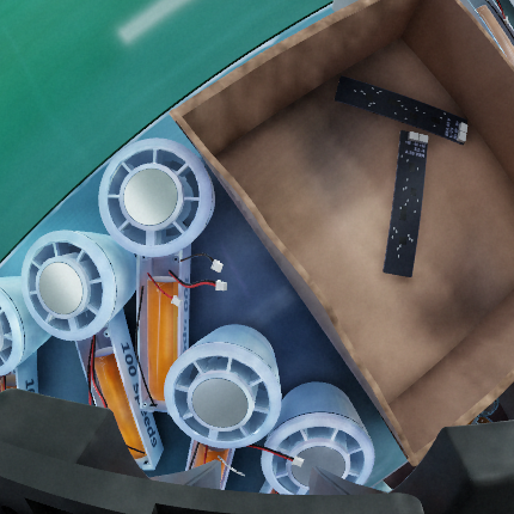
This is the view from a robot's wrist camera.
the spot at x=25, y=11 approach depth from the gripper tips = 19 centimeters
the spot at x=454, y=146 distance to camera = 23 centimeters
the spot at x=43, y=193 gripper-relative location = left: 17 centimeters, up: 9 centimeters, forward: 14 centimeters
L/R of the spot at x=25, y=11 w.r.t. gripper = left
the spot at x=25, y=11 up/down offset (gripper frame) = up: 25 centimeters
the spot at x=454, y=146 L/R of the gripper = right
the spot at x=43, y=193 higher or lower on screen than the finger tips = higher
